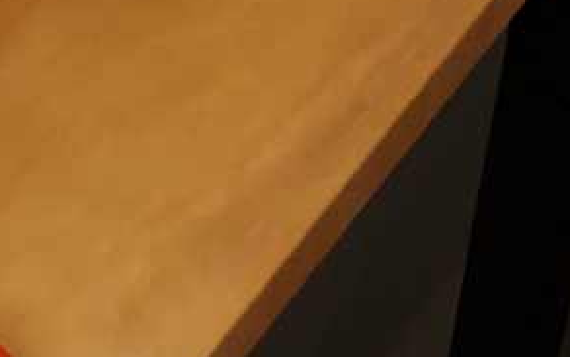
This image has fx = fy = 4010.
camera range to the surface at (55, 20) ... 80.9 centimeters
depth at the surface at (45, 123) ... 79.5 centimeters
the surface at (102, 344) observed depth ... 76.8 centimeters
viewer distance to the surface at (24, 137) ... 79.3 centimeters
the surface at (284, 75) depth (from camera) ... 80.5 centimeters
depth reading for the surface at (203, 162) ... 79.2 centimeters
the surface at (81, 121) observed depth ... 79.6 centimeters
